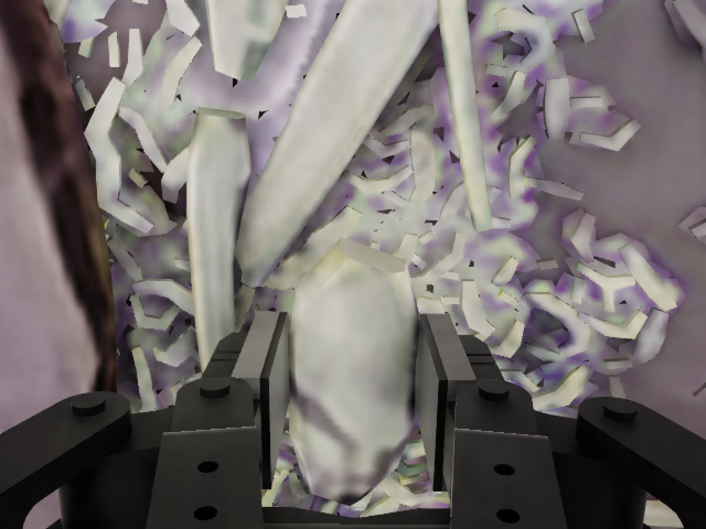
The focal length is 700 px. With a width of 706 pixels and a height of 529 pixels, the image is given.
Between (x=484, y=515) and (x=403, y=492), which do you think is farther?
(x=403, y=492)

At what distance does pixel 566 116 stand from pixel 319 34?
0.058 meters

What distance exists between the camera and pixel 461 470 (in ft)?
0.274

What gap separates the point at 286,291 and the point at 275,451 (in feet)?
0.210

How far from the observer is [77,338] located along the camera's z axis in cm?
16.8

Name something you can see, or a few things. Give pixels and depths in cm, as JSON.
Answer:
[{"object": "long pale wood offcut", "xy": [292, 172], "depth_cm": 16.0}, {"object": "pale wood chunk", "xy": [355, 438], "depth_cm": 15.9}]

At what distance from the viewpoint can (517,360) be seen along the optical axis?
198 mm

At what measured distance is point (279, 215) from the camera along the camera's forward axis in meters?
0.167

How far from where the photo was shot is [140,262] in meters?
0.187

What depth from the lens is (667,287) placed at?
171mm

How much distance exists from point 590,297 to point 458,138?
0.063 m

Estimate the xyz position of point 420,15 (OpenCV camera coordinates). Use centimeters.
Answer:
(1.3, -4.8, 13.5)

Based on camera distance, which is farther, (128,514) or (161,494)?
(128,514)

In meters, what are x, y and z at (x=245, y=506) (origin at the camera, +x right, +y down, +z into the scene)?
(-0.012, 0.026, 0.076)

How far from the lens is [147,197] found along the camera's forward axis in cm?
17.3

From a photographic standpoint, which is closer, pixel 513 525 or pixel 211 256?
pixel 513 525

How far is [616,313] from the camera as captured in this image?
0.179 m

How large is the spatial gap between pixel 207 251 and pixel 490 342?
84mm
